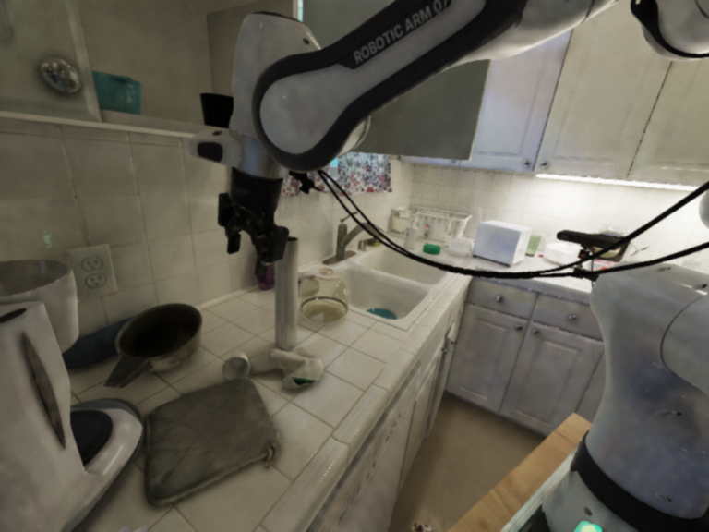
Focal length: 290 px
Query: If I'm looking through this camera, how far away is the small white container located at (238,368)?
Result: The small white container located at (238,368) lies at roughly 25.5 inches from the camera.
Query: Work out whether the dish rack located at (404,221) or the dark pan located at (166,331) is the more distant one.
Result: Ranking the dish rack located at (404,221) and the dark pan located at (166,331) by depth, the farther comes out as the dish rack.
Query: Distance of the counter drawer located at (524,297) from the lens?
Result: The camera is separated from the counter drawer located at (524,297) by 56.1 inches.
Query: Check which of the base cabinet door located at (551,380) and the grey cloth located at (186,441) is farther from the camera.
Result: Comparing how far the base cabinet door located at (551,380) and the grey cloth located at (186,441) are from the camera, the farther is the base cabinet door.
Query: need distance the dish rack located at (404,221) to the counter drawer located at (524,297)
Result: The estimated distance from the counter drawer located at (524,297) to the dish rack located at (404,221) is 32.6 inches.
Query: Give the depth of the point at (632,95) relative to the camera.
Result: Relative to the camera, the point at (632,95) sits at a depth of 50.2 inches.
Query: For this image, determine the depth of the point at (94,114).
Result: Along the camera's viewing axis, the point at (94,114) is 13.9 inches out.
